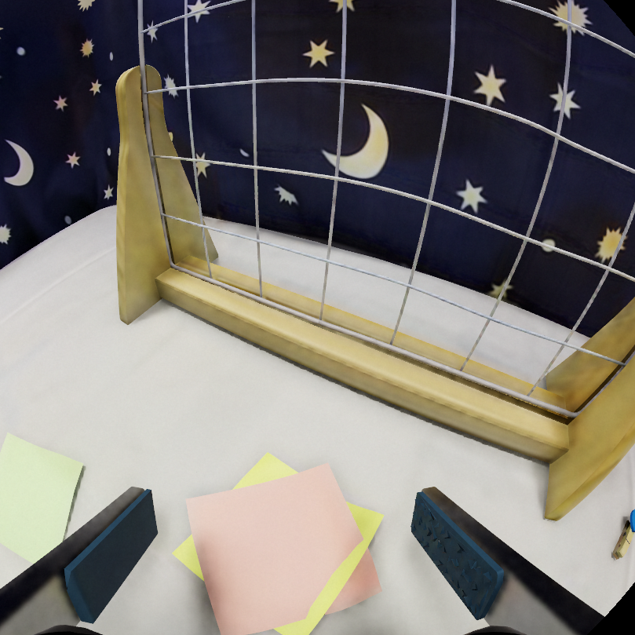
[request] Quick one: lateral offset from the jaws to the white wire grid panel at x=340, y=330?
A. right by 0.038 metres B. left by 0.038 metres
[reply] A. right by 0.038 metres
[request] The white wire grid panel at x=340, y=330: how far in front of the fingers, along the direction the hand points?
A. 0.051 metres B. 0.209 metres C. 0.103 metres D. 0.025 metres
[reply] C. 0.103 metres
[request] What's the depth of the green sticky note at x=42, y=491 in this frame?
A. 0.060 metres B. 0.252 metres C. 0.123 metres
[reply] C. 0.123 metres
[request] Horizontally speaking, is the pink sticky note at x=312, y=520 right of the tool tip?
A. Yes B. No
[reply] A. Yes
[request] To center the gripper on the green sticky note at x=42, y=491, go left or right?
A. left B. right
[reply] A. left
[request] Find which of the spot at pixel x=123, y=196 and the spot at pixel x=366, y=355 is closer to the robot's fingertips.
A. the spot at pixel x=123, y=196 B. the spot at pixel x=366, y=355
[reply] B. the spot at pixel x=366, y=355
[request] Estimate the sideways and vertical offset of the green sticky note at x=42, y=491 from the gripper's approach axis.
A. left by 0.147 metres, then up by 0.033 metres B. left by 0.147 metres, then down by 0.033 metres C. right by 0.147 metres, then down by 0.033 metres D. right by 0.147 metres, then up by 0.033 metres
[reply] B. left by 0.147 metres, then down by 0.033 metres
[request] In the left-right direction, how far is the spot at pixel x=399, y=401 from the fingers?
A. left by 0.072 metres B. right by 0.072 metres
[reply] B. right by 0.072 metres
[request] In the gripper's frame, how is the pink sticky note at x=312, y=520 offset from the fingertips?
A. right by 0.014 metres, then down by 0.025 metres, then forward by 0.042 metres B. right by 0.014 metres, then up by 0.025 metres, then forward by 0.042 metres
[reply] A. right by 0.014 metres, then down by 0.025 metres, then forward by 0.042 metres
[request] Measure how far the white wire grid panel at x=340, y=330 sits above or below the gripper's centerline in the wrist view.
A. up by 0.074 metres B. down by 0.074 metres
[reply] A. up by 0.074 metres
